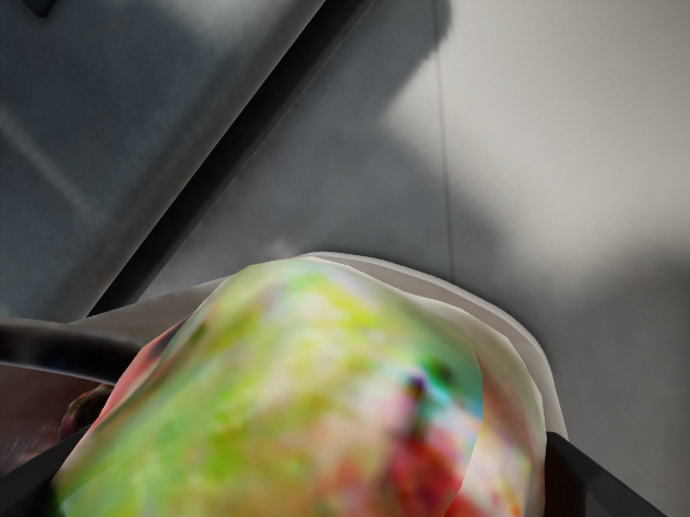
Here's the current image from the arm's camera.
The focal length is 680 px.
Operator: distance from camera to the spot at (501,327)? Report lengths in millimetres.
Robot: 582 mm.
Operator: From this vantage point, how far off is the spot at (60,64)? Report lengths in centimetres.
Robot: 49.7 cm.
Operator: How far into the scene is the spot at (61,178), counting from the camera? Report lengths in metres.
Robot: 0.520 m.
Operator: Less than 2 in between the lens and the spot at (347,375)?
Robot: Nope.
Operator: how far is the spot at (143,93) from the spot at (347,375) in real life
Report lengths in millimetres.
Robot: 451 mm.
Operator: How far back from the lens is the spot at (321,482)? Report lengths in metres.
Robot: 0.070 m.
